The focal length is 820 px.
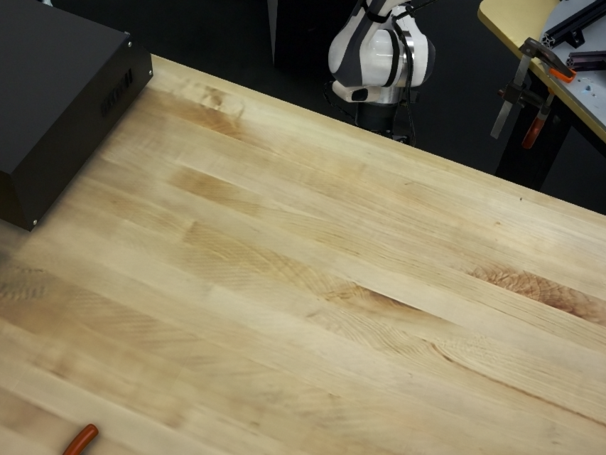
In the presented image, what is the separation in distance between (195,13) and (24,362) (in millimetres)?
1917

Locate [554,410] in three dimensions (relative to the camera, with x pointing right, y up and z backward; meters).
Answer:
(0.326, -0.237, -1.076)

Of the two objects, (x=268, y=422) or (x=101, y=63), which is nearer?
(x=268, y=422)

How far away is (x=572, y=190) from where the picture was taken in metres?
2.429

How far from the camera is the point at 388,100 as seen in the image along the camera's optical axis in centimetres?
152.2

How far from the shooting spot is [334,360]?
3.589 ft

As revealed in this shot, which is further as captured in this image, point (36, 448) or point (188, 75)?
point (188, 75)

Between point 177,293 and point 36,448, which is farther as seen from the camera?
point 177,293

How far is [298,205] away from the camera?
4.057ft

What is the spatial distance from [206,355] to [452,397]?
32.7 centimetres

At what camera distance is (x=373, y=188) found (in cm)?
126.5

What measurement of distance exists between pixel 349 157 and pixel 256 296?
29.1 centimetres

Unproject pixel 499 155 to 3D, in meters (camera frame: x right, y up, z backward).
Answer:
(0.588, 0.216, -2.487)

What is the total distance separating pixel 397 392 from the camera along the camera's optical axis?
1075 millimetres

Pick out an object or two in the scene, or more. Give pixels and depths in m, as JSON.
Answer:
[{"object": "red handled hex key", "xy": [80, 444], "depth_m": 0.988}]

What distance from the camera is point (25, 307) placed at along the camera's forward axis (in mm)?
1106

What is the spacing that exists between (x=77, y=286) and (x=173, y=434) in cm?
25.7

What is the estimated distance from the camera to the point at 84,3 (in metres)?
2.745
